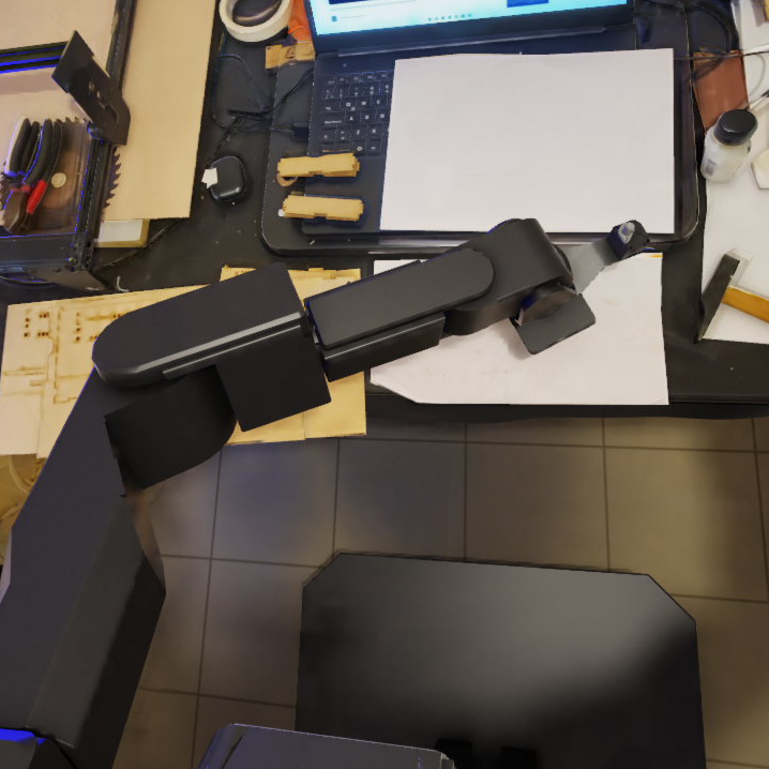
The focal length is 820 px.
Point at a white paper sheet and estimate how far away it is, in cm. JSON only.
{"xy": [450, 129], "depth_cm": 93.0}
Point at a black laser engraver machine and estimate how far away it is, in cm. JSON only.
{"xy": [105, 114], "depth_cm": 101.0}
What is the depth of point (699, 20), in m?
0.926
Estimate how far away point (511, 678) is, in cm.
126.4
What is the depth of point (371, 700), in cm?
130.8
